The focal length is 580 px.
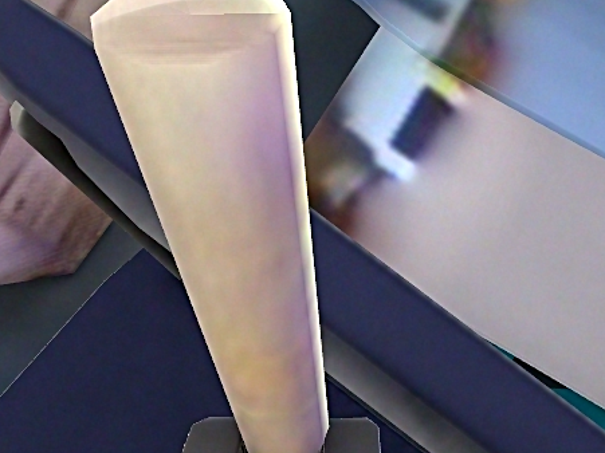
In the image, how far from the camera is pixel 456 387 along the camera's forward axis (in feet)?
0.471

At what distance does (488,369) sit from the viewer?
145 millimetres

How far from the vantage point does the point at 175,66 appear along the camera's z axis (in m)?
0.035

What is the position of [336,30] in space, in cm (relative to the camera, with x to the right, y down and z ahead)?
(6.1, -34.5, 101.7)

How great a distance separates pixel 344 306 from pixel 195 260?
0.102 metres

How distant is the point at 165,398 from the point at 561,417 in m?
0.308

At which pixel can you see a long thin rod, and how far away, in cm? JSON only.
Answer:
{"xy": [204, 178], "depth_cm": 4.1}

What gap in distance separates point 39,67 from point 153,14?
5.45 inches

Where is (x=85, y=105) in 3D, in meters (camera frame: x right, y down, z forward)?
(-0.057, -0.032, 0.159)

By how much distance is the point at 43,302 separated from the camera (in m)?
0.887

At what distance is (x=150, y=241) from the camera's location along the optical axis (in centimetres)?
30.3

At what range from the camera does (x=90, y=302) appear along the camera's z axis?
1.369 feet

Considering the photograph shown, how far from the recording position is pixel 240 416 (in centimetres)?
7.4

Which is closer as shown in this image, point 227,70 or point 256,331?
point 227,70

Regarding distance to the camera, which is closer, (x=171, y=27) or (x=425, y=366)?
(x=171, y=27)

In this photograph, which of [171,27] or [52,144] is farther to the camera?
[52,144]

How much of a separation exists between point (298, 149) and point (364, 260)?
0.108m

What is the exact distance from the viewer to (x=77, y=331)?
411mm
